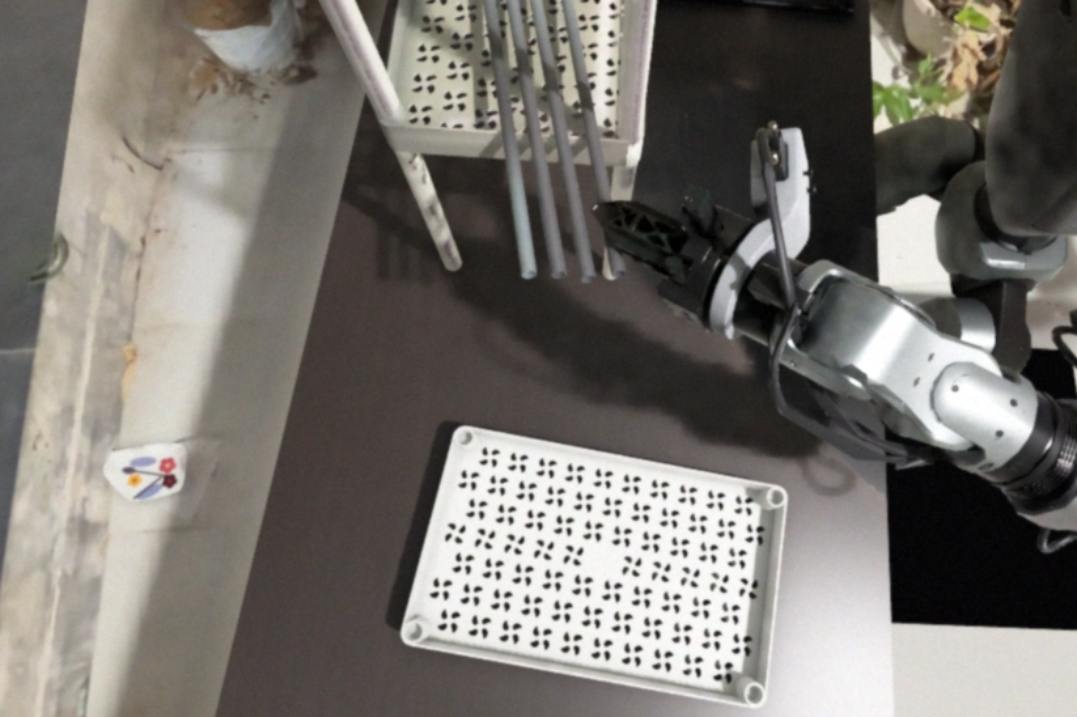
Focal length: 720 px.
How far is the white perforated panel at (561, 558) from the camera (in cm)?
63.7
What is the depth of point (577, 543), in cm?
64.9
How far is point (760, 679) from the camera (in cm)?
61.2
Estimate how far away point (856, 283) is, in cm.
36.9
